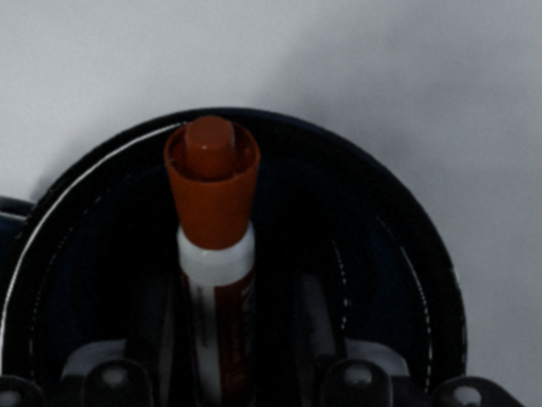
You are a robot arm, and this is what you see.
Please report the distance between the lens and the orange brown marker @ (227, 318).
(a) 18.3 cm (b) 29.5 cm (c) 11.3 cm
a
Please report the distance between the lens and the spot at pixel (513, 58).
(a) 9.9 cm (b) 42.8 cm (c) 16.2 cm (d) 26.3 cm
d
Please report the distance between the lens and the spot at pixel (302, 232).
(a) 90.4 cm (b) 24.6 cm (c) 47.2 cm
b
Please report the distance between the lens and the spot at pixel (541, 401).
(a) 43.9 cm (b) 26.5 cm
b
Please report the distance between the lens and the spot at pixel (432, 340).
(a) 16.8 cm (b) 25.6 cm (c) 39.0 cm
a
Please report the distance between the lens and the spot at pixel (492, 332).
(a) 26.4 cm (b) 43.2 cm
a
